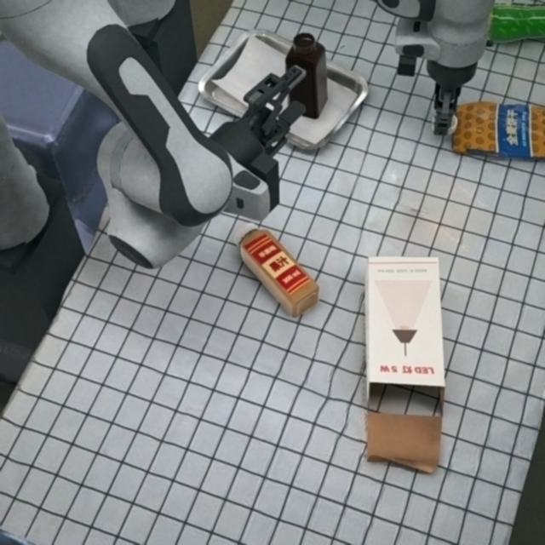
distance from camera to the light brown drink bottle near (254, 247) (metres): 1.4
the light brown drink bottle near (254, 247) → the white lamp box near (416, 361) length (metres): 0.3
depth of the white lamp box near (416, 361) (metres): 1.3
